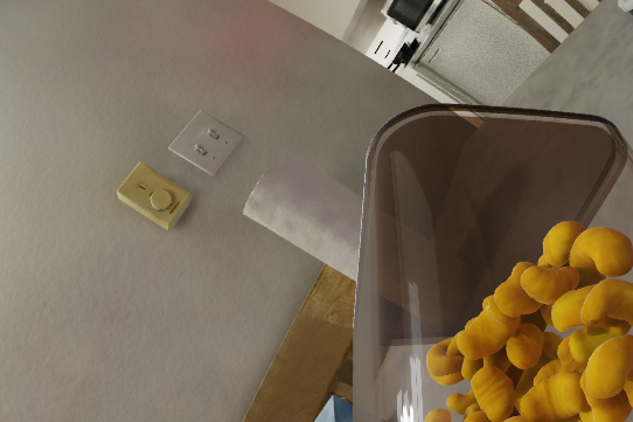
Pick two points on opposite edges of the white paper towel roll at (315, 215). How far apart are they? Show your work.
Actual size: about 9.2 cm
Edge pixels: (297, 246), (337, 181)
Size in the image = sqrt((337 - 297)^2 + (246 - 181)^2) = 76 px
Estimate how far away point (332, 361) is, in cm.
68.3
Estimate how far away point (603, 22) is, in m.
0.52
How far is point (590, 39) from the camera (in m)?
0.54
